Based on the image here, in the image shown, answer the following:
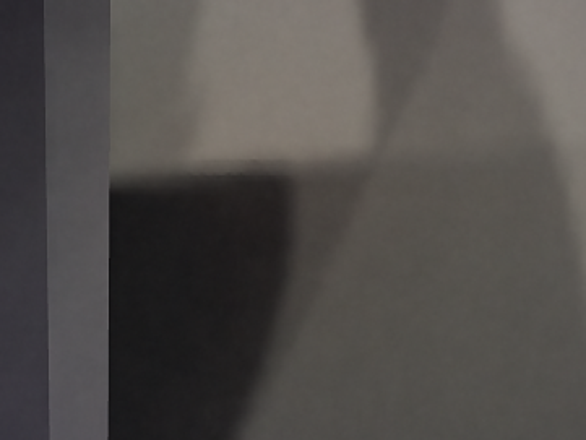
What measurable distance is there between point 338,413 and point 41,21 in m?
0.360

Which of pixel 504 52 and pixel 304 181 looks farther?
pixel 304 181

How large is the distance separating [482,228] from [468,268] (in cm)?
2.6

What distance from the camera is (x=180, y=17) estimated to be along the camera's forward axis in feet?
1.435

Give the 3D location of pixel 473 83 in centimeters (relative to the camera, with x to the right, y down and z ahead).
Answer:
(9.9, -7.5, 43.0)

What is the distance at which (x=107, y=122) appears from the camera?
0.247 m

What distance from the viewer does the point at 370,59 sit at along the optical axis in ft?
1.418

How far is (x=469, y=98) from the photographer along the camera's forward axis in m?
0.432

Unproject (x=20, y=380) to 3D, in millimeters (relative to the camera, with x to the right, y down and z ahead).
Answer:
(-78, 46, 217)

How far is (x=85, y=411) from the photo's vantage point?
0.250 m

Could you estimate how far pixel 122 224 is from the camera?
0.476 metres

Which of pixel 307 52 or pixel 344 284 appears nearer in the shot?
pixel 307 52

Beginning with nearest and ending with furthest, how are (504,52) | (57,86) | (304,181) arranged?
(57,86)
(504,52)
(304,181)

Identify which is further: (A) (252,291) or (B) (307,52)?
(A) (252,291)

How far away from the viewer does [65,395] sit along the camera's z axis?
0.756ft

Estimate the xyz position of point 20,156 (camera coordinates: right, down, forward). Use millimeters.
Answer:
(-73, -17, 200)

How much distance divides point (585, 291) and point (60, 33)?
35.2cm

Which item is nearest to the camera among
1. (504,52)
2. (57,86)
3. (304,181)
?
(57,86)

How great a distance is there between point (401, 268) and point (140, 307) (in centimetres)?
16.7

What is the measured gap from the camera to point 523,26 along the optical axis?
16.49 inches

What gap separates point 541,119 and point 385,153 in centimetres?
8.6

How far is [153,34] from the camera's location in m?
0.442

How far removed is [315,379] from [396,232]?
0.355 feet
